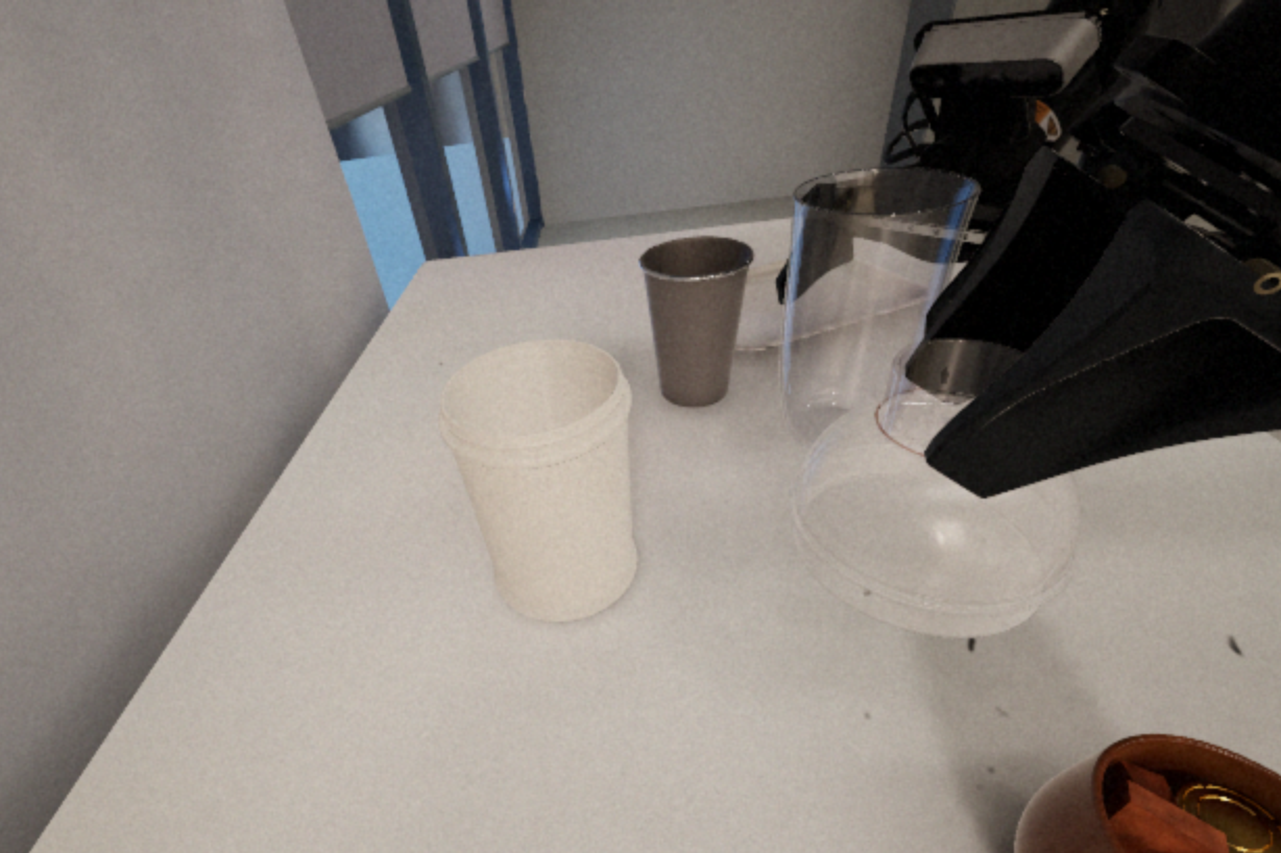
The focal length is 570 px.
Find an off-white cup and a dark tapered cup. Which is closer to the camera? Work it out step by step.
Off-white cup: pixel (501, 430), depth ≈ 36.2 cm
Dark tapered cup: pixel (704, 343), depth ≈ 45.5 cm
Compare the depths: 36.2 < 45.5
Answer: off-white cup
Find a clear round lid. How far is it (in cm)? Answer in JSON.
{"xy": [1012, 553], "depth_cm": 16.0}
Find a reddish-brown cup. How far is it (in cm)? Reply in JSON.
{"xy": [1077, 843], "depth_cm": 17.9}
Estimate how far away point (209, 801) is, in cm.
29.0
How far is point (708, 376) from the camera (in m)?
0.48
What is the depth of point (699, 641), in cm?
32.5
